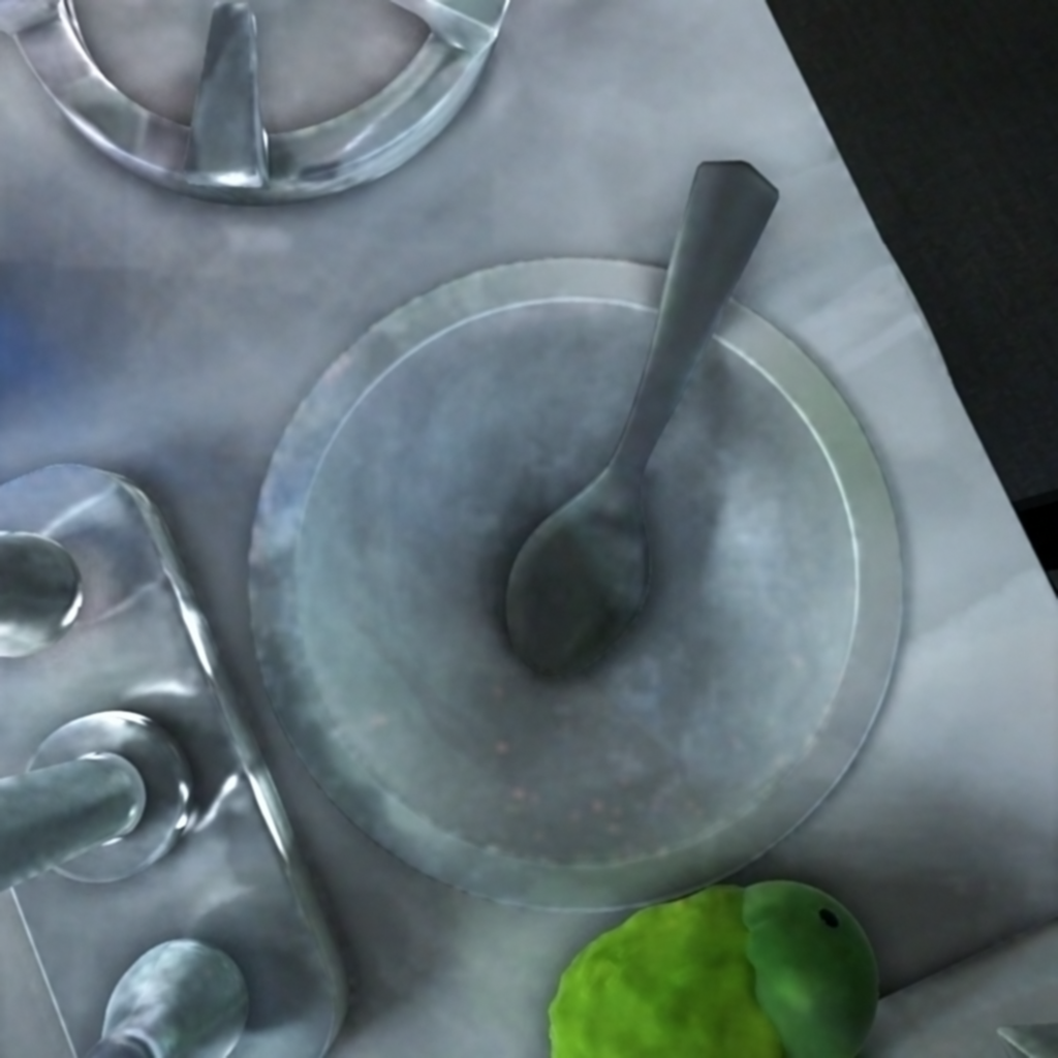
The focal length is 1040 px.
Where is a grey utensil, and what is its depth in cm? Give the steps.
Pixel: (598, 536)
Edges: (537, 673), (765, 178)
Size in the image = √((765 − 537)² + (673 − 178)²) = 545 px
Actual size ≈ 15.5 cm
Depth = focal length × actual size / size in the image = 1040 × 15.5 / 545 = 29.6 cm
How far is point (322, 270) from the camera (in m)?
0.273
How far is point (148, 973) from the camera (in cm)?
21.6
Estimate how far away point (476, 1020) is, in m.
0.253
